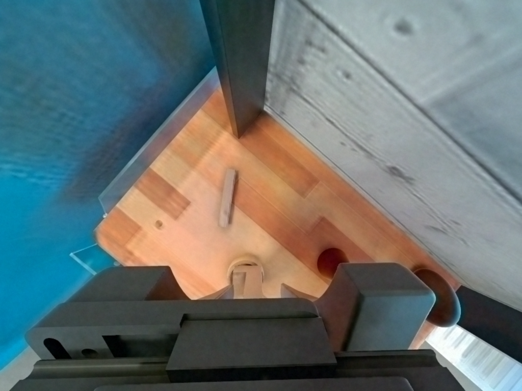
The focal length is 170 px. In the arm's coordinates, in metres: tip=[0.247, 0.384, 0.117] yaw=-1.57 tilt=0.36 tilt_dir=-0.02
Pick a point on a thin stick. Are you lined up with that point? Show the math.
Thin stick: at (226, 197)
Going straight down, the gripper lands at: (257, 269)
Offset right in the image ~ -0.034 m
Offset up in the image ~ 0.079 m
Image right, in the arm's axes = (cos(yaw), sin(yaw)) = (cos(-1.57), sin(-1.57)) = (0.001, -1.000)
Image up, in the arm's axes = (-sin(yaw), cos(yaw)) = (1.000, 0.001)
Move = offset right * image right + offset up * image up = -0.034 * (0.001, -1.000) + 0.079 * (1.000, 0.001) = (0.079, 0.034) m
Goal = tip + move = (0.247, 0.384) + (0.079, 0.034) = (0.326, 0.418) m
Length of the move = sqrt(0.079**2 + 0.034**2) = 0.086 m
Lined up (within 0.02 m)? 0.086 >= 0.02, so no
